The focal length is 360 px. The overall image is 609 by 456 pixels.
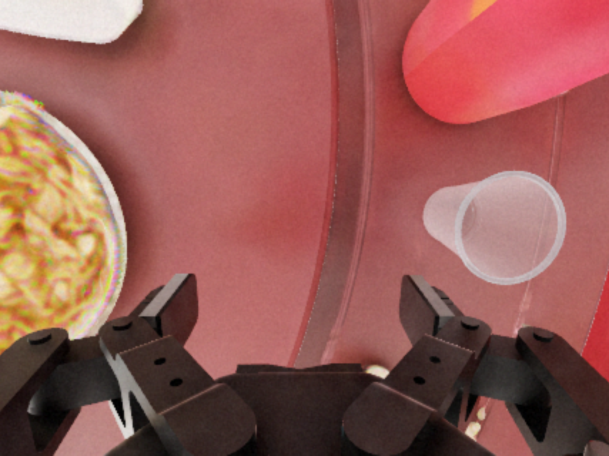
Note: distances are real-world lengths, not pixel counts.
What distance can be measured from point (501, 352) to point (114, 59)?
0.858 ft

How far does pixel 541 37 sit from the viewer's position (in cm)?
13.9

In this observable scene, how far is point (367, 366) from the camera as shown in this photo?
28.8 centimetres

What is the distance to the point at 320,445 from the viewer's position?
6.5 centimetres

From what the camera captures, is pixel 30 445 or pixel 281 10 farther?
pixel 281 10

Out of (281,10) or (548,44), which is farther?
(281,10)

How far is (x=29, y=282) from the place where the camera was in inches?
8.71

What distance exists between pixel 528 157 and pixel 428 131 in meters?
0.087

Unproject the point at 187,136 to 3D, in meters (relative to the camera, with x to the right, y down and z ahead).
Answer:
(-0.077, -0.061, 0.238)

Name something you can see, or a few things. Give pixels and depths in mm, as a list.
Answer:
- clear cup [517,225]: 241 mm

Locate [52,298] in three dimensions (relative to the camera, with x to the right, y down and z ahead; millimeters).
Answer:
(-159, 45, 231)

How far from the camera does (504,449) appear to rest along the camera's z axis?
32.0 centimetres

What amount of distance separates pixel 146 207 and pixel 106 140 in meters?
0.049

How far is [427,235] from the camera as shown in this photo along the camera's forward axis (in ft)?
0.949

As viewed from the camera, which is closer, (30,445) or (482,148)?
(30,445)

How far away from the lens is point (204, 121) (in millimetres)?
237

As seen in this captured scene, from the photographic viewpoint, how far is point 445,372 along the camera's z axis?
2.98 inches

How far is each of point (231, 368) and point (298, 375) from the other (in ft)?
0.648
